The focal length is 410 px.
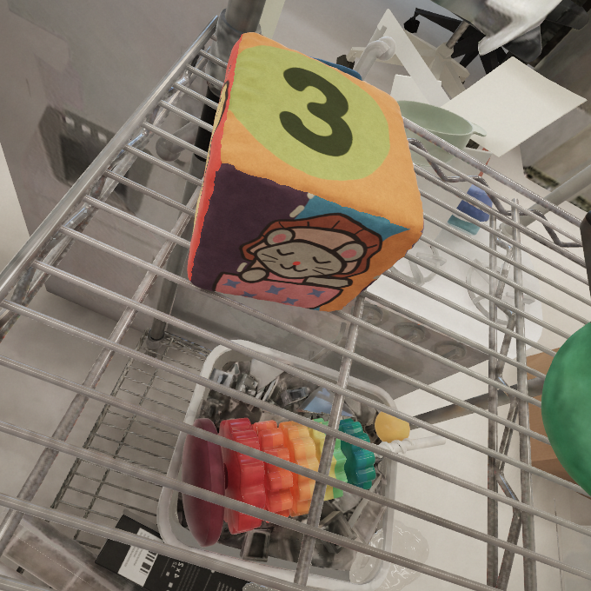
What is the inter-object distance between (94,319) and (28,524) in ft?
1.38

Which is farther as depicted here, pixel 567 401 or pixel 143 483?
pixel 143 483

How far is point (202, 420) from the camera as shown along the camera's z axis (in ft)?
1.80

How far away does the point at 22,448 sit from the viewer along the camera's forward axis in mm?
735

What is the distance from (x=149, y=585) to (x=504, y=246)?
55.7 centimetres

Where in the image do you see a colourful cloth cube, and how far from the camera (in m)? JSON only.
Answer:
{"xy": [277, 179], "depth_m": 0.130}

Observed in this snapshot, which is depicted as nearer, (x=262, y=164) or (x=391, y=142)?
(x=262, y=164)

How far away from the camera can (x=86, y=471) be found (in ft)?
2.48

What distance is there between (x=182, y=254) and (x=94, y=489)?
0.52 m

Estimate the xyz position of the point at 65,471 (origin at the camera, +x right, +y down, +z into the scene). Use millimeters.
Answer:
(-411, 314, 744)

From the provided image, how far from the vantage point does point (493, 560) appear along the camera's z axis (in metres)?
0.22

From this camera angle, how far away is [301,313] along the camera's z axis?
690mm

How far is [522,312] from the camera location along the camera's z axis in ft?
0.89

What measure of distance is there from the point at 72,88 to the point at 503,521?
1.23 m

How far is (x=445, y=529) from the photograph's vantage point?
96.4 centimetres

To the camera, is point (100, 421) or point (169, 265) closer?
point (169, 265)

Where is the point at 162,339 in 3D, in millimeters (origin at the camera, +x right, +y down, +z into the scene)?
(-245, 81, 769)

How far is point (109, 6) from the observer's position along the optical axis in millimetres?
339
